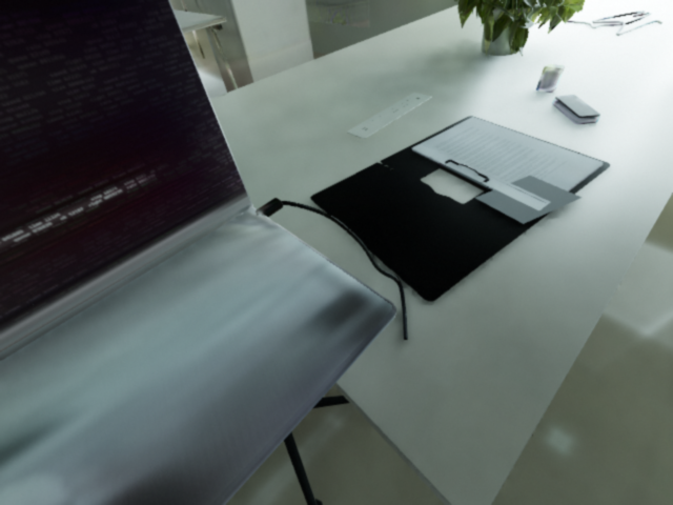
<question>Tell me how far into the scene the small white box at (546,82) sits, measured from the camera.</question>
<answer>80.1 cm.</answer>
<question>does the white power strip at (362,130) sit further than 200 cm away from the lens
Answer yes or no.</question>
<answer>No.</answer>
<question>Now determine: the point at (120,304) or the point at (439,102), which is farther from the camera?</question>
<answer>The point at (439,102).</answer>
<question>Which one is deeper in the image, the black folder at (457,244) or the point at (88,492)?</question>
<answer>The black folder at (457,244).</answer>
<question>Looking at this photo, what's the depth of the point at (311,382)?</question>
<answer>23.2 cm.</answer>
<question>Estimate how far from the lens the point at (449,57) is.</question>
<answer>108.2 cm.</answer>
